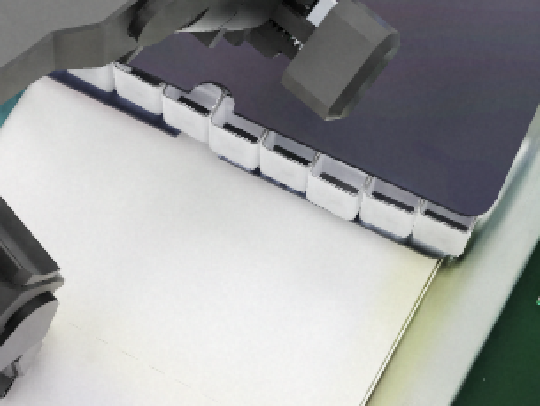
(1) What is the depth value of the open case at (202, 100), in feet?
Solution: 4.1
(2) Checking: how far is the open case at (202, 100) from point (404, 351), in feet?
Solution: 0.7
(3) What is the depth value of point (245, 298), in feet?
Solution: 4.1
